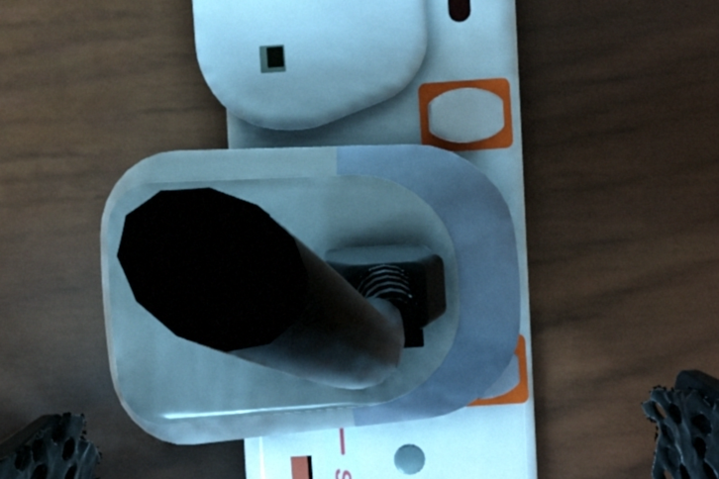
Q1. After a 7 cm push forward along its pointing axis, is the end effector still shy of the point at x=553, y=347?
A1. No.

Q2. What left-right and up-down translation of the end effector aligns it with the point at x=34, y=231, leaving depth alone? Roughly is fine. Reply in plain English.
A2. 8 cm to the left and 1 cm up to line up with the point at x=34, y=231.

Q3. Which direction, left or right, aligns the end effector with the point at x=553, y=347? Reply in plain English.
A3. Right, I think.

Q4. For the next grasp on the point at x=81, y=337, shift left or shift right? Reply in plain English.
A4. Left!

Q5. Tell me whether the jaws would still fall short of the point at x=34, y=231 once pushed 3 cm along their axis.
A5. Yes.

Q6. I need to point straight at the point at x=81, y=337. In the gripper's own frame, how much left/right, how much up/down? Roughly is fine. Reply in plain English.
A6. To center the point at x=81, y=337 on the tool axis, the gripper moves 7 cm to the left and 2 cm down.

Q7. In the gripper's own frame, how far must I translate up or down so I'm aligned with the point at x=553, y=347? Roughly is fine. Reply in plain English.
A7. In gripper coordinates, the vertical correction needed to align with the point at x=553, y=347 is 2 cm down.

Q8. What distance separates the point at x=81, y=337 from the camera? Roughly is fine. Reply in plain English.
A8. About 15 cm from the camera.

